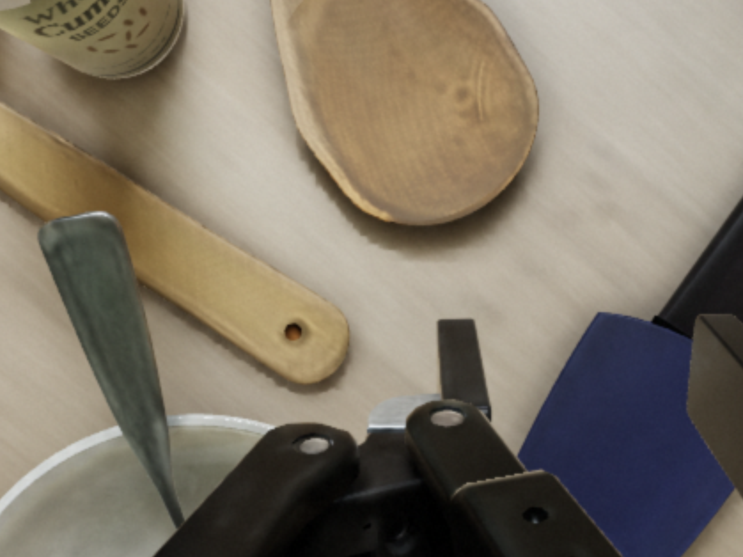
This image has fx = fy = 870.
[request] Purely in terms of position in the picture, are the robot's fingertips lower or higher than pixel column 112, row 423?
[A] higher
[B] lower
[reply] [A] higher
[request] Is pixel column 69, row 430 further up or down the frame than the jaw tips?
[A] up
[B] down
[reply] [B] down
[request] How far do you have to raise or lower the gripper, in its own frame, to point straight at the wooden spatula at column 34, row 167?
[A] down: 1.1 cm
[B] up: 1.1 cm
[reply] [B] up: 1.1 cm
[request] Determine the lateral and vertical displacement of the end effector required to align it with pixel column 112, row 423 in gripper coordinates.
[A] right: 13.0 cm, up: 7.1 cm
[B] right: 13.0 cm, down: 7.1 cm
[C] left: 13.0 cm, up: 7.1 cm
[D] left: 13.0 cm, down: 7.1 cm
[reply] [D] left: 13.0 cm, down: 7.1 cm
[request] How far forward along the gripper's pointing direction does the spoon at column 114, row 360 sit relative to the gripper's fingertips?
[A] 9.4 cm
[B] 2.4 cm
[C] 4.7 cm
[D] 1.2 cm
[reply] [C] 4.7 cm
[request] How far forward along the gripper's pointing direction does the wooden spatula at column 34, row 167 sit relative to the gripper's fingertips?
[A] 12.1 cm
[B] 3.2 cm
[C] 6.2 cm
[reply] [A] 12.1 cm
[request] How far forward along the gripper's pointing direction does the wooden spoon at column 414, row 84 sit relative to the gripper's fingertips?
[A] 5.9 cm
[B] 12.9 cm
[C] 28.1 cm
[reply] [B] 12.9 cm
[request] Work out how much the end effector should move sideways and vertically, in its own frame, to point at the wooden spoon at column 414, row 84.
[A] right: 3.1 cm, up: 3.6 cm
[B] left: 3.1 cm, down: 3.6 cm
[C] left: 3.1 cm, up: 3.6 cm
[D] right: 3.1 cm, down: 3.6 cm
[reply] [C] left: 3.1 cm, up: 3.6 cm
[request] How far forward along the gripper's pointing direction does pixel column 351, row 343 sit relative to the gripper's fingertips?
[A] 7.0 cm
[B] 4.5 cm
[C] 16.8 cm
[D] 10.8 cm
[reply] [D] 10.8 cm
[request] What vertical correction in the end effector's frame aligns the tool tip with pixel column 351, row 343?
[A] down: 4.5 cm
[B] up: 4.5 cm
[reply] [A] down: 4.5 cm
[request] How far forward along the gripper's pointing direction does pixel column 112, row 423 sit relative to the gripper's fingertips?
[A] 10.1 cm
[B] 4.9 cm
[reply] [A] 10.1 cm
